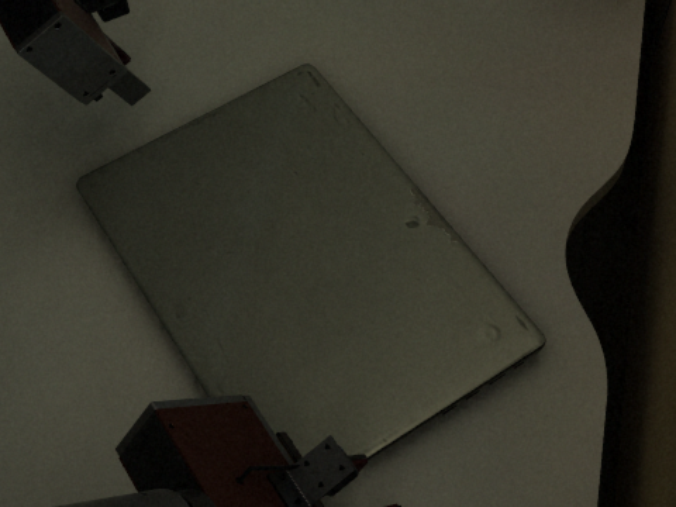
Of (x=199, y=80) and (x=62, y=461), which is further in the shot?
(x=199, y=80)

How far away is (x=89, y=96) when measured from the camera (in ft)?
2.669

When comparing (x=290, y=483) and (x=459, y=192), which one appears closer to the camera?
(x=290, y=483)

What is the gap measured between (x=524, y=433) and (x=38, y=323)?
0.407 m

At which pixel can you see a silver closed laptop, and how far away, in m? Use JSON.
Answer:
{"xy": [264, 296], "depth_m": 0.850}

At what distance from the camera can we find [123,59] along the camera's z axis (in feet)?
3.054

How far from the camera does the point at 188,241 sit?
884 millimetres

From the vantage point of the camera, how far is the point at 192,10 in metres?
1.062

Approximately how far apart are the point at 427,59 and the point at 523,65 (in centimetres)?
9.4

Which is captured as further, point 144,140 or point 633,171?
point 633,171

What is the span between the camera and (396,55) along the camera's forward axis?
3.337 feet

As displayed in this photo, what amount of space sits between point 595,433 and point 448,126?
32.5 centimetres

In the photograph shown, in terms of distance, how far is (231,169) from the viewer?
36.28 inches

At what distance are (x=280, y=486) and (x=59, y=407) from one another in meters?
0.283

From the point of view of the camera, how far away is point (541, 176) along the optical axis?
36.59 inches

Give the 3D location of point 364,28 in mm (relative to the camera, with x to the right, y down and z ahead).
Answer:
(26, -226, 1039)

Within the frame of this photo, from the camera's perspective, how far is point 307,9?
41.60 inches

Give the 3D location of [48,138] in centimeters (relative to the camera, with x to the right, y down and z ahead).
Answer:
(-27.0, -10.7, 97.6)
